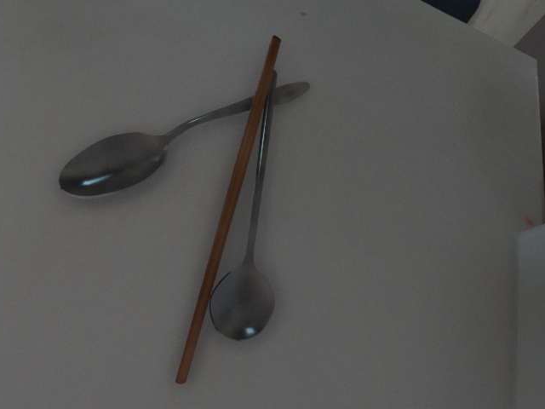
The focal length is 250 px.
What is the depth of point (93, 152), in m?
0.144
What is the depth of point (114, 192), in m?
0.135
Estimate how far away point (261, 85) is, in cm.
18.1
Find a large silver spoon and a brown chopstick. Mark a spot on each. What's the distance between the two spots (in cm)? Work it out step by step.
Large silver spoon: at (135, 153), depth ≈ 15.3 cm
Brown chopstick: at (222, 228), depth ≈ 13.8 cm
Difference across the image ≈ 7.2 cm
Depth difference = 15.3 - 13.8 = 1.5 cm
Total distance = √(difference across the image² + depth difference²) = √(7.2² + 1.5²) = 7.4 cm
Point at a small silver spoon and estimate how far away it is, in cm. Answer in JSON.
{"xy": [241, 290], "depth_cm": 13.3}
